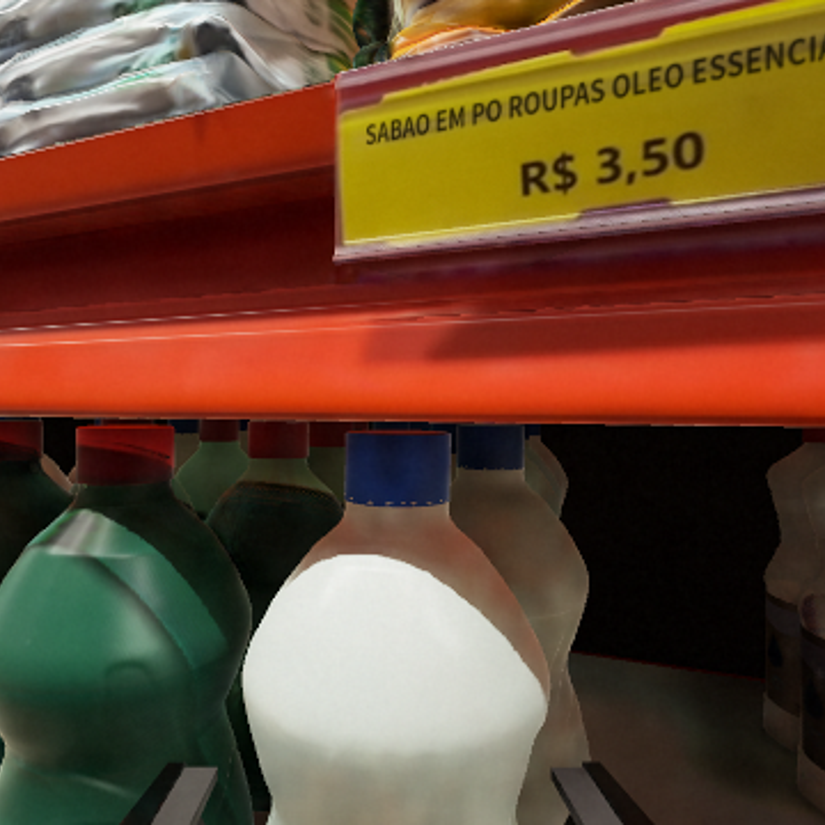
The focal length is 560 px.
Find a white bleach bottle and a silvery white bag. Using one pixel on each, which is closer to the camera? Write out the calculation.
White bleach bottle: at (367, 638), depth ≈ 11.3 cm
Silvery white bag: at (280, 56), depth ≈ 14.2 cm
Compare the depths: 11.3 < 14.2
Closer to the camera: white bleach bottle
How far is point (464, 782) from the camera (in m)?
0.107
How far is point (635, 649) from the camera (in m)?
0.592
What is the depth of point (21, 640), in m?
0.134
